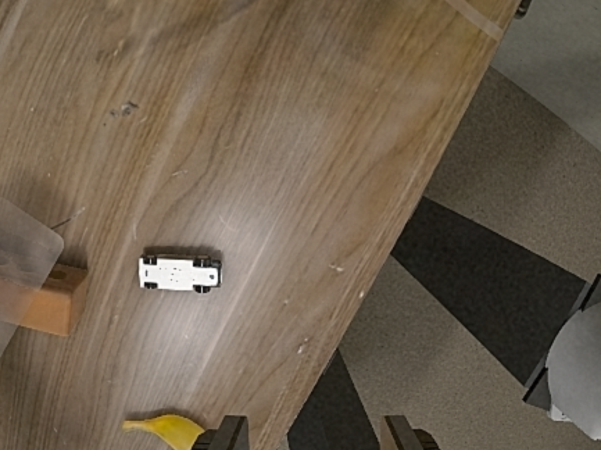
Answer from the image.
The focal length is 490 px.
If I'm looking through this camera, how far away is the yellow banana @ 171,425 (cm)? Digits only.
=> 41.8
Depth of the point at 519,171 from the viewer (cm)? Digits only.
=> 136.3
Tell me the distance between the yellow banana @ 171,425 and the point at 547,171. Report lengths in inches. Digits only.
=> 53.3
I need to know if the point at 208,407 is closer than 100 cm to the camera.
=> yes
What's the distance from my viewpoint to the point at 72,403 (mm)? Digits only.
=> 426
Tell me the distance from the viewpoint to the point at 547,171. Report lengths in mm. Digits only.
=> 1375
